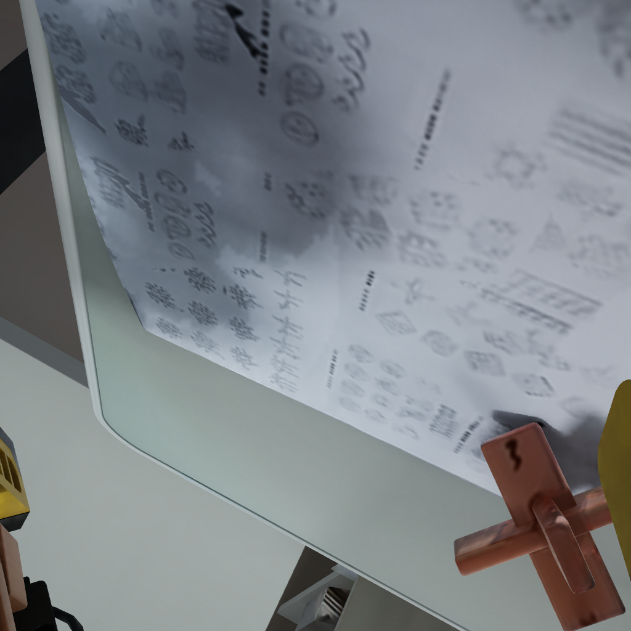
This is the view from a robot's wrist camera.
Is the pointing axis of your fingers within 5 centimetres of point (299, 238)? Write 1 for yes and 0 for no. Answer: 0
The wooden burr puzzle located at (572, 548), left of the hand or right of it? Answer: The answer is right.
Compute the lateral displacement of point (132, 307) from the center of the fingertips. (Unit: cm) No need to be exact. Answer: 10 centimetres to the left to line up with point (132, 307).
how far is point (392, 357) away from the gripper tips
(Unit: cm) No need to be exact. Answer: I estimate 24 centimetres.
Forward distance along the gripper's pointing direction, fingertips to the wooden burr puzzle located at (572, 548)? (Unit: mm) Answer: The wooden burr puzzle located at (572, 548): 109 millimetres.
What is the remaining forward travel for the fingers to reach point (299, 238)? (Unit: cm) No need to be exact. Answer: 19 centimetres more.
